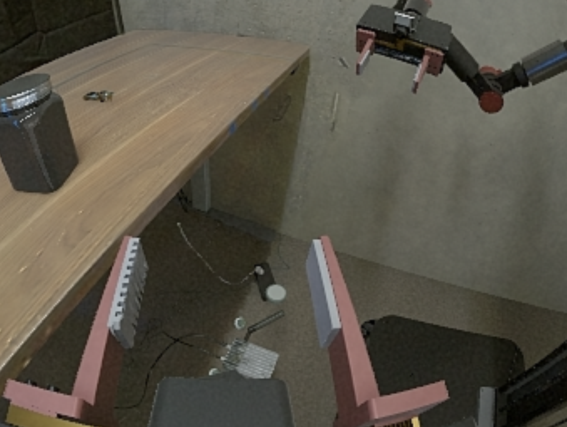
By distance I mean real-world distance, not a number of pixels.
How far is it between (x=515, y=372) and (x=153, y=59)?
4.713ft

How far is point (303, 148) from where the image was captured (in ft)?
3.904

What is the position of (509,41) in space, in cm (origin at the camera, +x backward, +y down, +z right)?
(-72.0, -49.3, 73.1)

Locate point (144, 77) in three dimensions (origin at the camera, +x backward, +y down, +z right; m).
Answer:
(-0.610, -0.299, -0.301)

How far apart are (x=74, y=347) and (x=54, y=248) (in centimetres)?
98.3

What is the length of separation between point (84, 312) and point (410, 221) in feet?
4.456

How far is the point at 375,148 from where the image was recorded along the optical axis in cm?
110.1

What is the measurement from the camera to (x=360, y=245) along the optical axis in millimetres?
1402

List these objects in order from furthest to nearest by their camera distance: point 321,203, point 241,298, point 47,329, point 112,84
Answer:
point 321,203
point 241,298
point 112,84
point 47,329

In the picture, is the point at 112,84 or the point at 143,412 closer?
the point at 112,84

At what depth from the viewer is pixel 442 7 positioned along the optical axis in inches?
28.97

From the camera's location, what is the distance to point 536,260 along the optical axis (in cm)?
114.7

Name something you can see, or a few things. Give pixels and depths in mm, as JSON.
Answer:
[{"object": "dark translucent jar", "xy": [27, 131], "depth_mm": 250}, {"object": "silver jar lid", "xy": [19, 91], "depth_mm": 234}]

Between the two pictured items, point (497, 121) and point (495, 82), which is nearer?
point (495, 82)

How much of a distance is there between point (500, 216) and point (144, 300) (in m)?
1.460

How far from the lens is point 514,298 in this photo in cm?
131.3

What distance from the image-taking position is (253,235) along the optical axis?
4.801ft

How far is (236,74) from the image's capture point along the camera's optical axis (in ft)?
2.145
